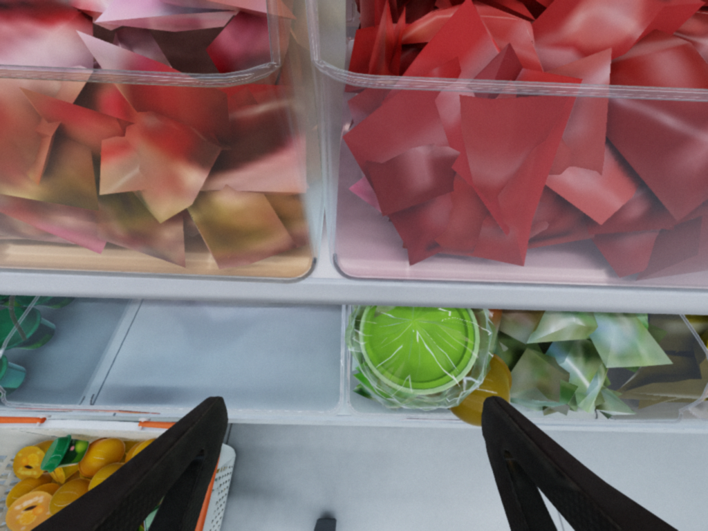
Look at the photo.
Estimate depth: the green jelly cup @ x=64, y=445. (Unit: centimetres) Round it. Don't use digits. forty-nine centimetres
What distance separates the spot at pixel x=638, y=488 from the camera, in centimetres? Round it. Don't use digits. sixty-three centimetres
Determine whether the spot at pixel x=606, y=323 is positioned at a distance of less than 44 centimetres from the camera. yes
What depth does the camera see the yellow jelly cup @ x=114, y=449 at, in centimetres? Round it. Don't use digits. fifty-three centimetres
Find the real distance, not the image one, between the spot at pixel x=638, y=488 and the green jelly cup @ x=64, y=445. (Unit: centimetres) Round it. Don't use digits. one hundred twenty-seven centimetres
